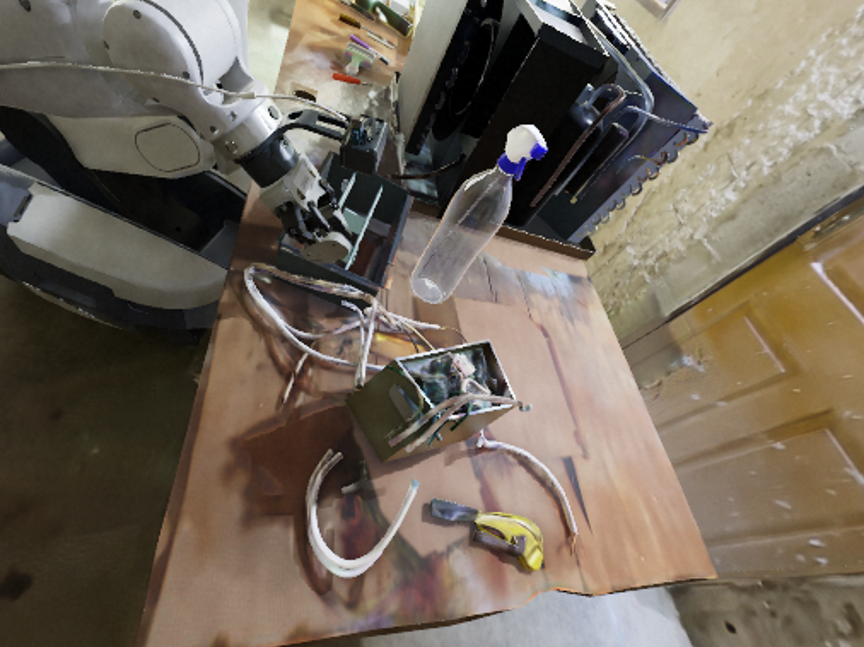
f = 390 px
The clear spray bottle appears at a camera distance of 56.2 centimetres.
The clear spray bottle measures 7.3 centimetres across.
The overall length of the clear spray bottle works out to 23.1 centimetres.
